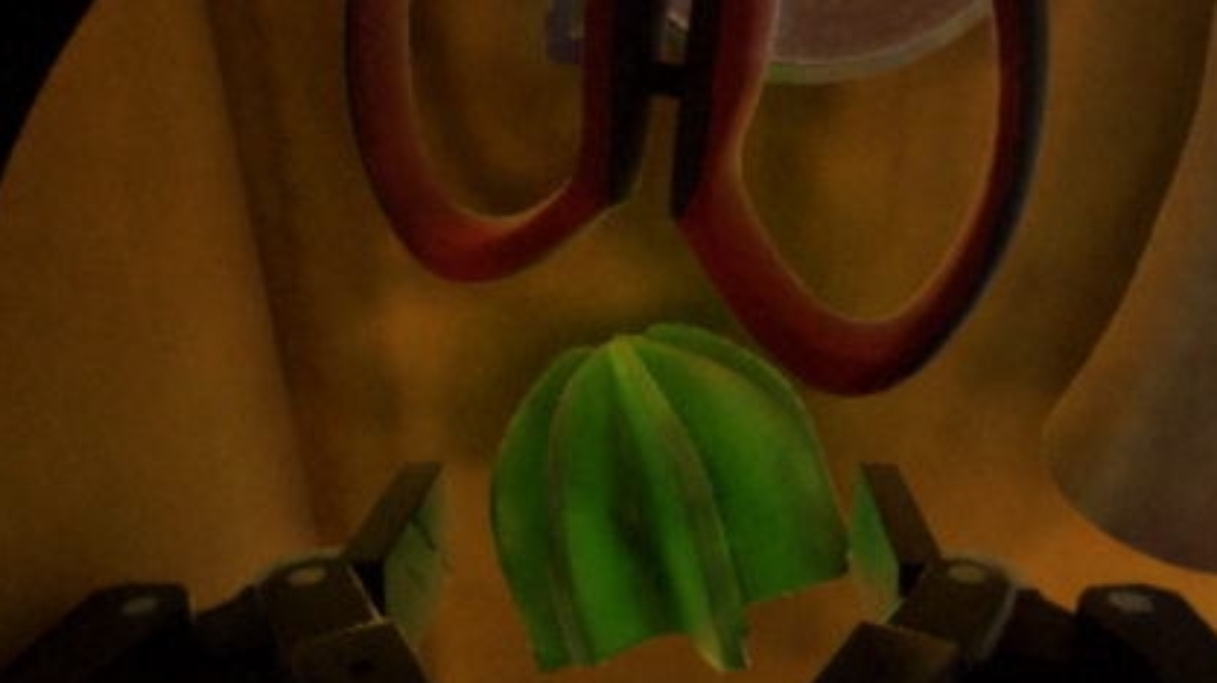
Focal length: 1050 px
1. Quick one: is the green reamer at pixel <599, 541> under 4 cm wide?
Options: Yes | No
No
